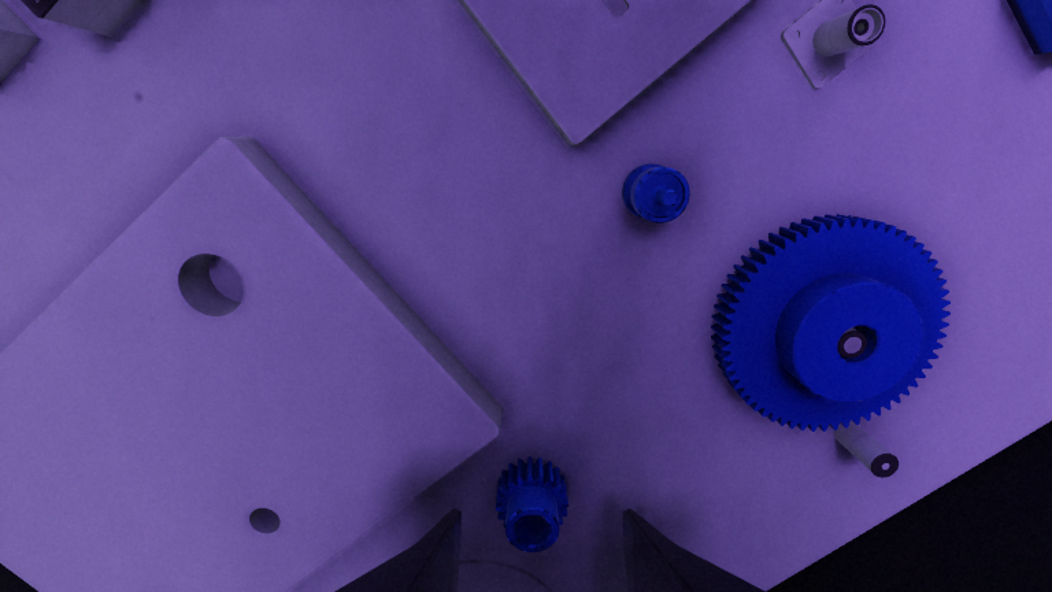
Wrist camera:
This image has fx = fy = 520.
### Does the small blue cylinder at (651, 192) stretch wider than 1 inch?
No.

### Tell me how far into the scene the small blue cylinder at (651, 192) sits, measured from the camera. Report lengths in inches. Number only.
5.1

